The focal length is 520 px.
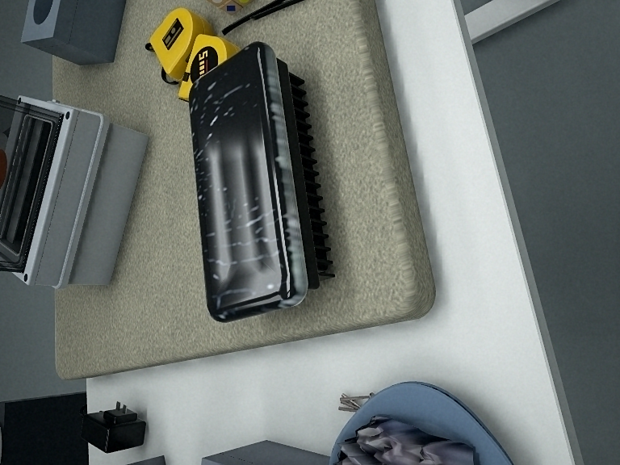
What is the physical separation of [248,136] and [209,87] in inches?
2.86

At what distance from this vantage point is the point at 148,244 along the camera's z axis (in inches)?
22.86

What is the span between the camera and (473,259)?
39.8 centimetres

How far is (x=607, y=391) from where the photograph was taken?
3.116 feet

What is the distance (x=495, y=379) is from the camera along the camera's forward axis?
14.87 inches

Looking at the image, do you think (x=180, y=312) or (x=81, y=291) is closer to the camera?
(x=180, y=312)

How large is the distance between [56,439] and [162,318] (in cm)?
53.2

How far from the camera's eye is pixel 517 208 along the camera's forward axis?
109.0cm

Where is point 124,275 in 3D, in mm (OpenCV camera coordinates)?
(-215, 50, 601)

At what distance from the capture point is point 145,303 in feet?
1.870

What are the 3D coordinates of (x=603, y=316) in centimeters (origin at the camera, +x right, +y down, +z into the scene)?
(54.7, 15.7, 96.8)

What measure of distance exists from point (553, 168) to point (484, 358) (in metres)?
0.796

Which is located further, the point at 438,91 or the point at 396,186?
the point at 438,91

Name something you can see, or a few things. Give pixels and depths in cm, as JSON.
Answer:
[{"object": "glossy black box", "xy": [266, 153], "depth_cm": 39.7}, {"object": "small screws", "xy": [344, 399], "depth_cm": 44.8}, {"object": "black power adapter", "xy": [127, 429], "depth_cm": 59.5}]

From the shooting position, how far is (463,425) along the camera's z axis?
0.363 m

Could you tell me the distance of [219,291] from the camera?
41.0 cm

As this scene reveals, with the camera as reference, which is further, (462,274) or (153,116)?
(153,116)

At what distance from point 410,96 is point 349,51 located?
65mm
